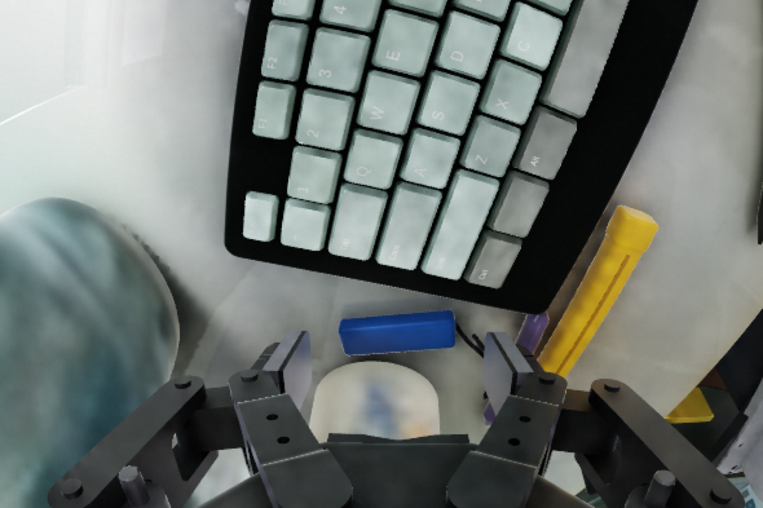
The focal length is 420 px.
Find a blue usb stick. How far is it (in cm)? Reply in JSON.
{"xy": [420, 338], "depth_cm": 17.1}
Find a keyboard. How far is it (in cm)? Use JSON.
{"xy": [404, 96], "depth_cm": 10.4}
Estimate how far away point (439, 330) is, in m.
0.168
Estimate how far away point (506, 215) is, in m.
0.128
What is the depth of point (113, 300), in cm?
12.5
